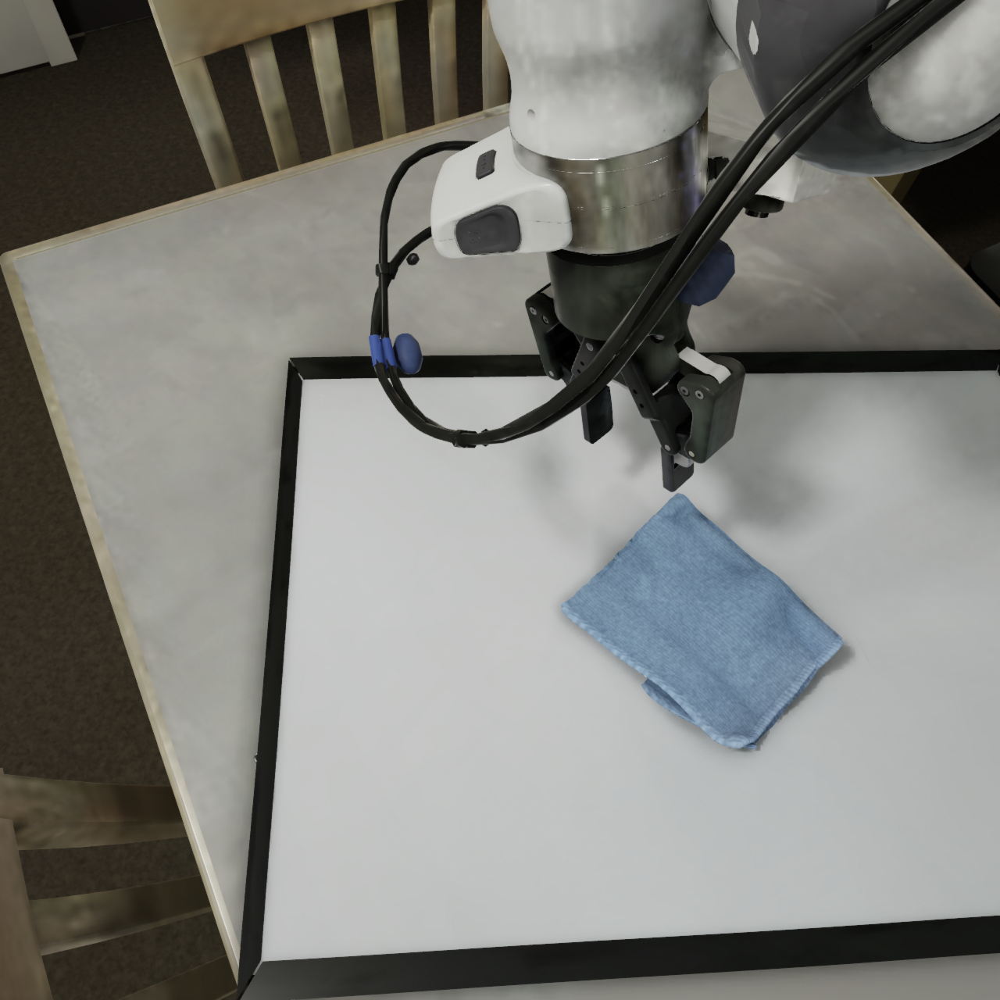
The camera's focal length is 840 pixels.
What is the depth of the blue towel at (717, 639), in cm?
53.3
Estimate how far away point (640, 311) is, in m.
0.278
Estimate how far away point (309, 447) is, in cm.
61.9
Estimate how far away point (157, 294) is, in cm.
69.2
